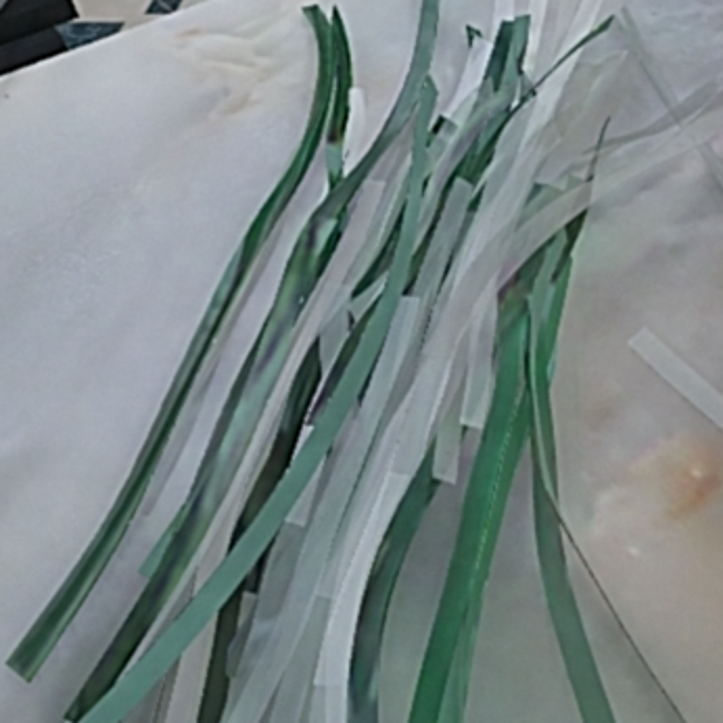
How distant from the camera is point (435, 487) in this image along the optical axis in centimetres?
31.6

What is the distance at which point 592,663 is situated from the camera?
0.878 ft

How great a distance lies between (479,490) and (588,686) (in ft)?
0.262

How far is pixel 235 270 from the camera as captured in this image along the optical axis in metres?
0.381

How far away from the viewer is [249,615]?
11.64 inches

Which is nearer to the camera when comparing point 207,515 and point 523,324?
point 207,515

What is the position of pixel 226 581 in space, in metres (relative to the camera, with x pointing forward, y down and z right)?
(0.286, 0.071, -0.041)

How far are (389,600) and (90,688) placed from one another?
92 mm

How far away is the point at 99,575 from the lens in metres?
0.312

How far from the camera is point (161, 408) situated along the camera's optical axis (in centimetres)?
34.8

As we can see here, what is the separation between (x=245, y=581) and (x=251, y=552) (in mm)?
19

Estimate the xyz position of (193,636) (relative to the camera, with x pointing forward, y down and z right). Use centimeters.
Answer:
(28.0, 8.6, -5.1)

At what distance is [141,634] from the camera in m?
0.281

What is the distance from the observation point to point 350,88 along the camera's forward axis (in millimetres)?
469

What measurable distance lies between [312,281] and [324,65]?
0.486 feet

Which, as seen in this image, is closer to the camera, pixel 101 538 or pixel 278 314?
pixel 101 538

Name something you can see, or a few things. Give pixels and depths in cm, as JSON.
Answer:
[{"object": "white strip", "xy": [314, 554], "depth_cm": 30.2}, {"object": "grey-green strip", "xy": [458, 151], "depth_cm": 41.0}]

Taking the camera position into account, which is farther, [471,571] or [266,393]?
[266,393]
